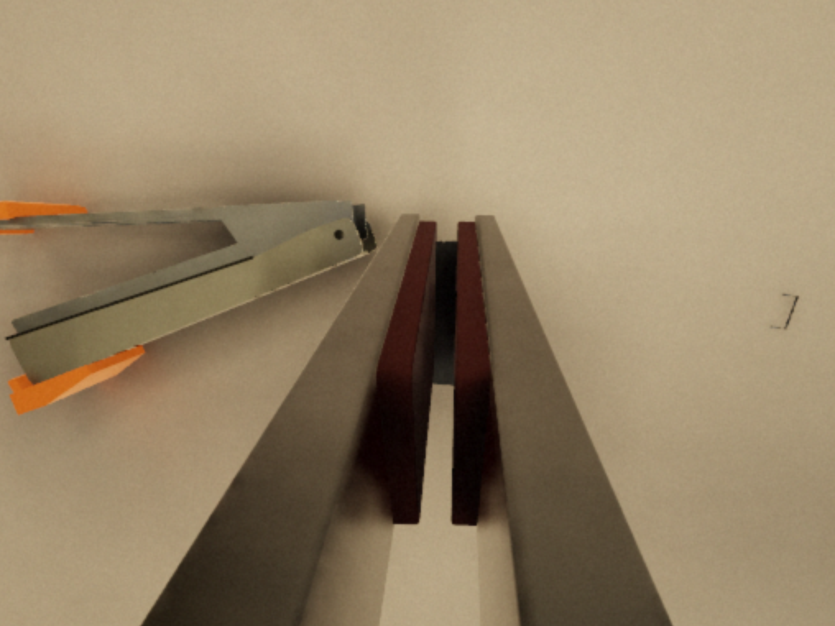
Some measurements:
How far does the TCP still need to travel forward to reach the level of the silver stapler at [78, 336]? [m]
0.005 m
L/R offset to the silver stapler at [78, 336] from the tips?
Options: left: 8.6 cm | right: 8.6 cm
left: 8.6 cm
